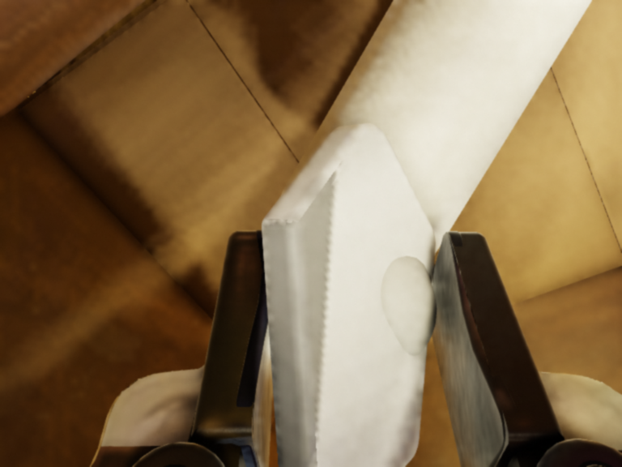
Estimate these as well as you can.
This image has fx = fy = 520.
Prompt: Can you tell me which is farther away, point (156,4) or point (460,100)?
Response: point (156,4)

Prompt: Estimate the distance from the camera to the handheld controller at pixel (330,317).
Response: 7.1 centimetres

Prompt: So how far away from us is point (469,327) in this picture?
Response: 7.2 centimetres

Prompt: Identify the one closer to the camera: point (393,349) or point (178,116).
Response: point (393,349)

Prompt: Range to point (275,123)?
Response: 17.4 centimetres

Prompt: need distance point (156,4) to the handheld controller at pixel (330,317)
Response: 12.8 centimetres

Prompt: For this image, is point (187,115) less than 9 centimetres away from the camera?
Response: no

